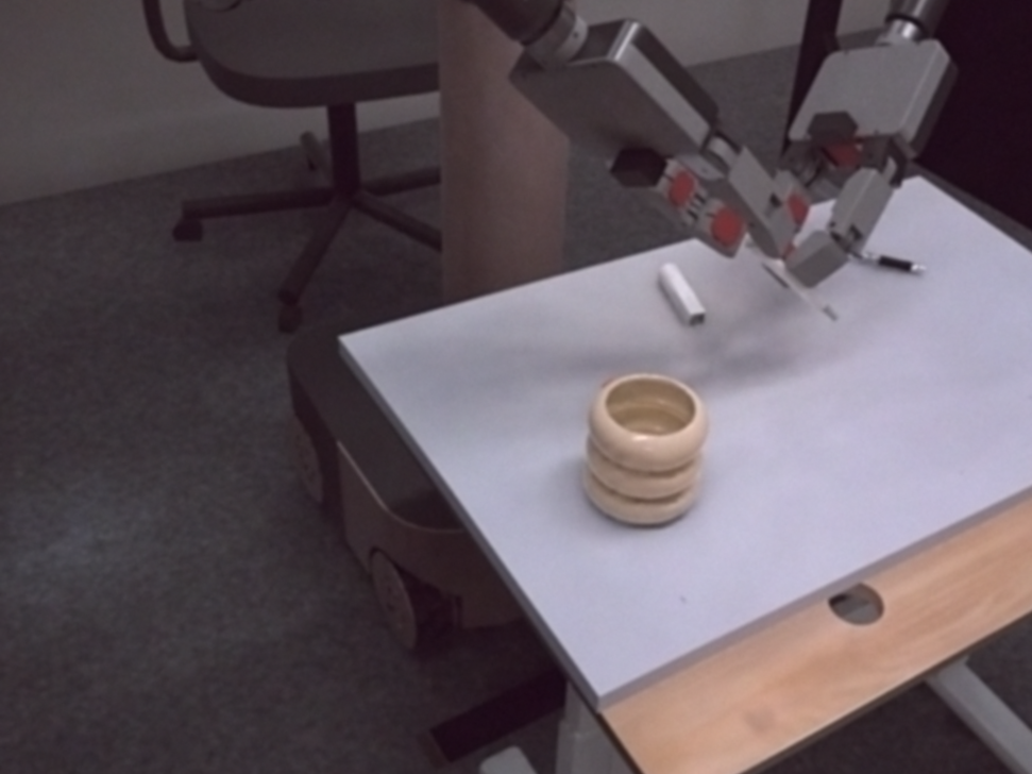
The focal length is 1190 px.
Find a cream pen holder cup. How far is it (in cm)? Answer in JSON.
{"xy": [660, 473], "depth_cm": 99.3}
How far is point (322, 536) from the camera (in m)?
1.794
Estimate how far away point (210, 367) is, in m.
2.062
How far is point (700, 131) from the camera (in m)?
0.928
